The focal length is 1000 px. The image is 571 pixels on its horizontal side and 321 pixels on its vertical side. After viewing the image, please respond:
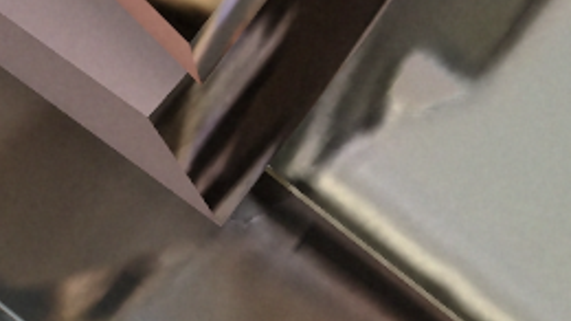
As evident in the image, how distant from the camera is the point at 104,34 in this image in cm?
19.9

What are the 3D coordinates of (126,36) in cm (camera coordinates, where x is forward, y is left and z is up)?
(19.8, 3.1, 2.5)

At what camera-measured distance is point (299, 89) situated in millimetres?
244

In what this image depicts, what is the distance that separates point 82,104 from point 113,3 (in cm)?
4.0

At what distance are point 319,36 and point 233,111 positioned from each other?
0.097ft

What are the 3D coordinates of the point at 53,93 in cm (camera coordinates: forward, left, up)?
(24.7, 5.7, 1.7)

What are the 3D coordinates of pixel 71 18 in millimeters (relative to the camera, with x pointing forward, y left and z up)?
(200, 42, 28)

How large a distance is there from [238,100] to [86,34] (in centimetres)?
3.8

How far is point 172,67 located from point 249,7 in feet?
0.07

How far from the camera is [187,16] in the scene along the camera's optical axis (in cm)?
17.0

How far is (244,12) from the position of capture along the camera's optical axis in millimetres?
186

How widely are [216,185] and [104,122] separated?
0.098ft

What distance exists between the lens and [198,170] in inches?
8.89

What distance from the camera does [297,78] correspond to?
23.9cm

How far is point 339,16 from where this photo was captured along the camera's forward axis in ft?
0.78

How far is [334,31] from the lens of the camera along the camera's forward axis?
0.790 feet

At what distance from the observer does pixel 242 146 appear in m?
0.24

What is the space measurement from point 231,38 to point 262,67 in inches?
1.29
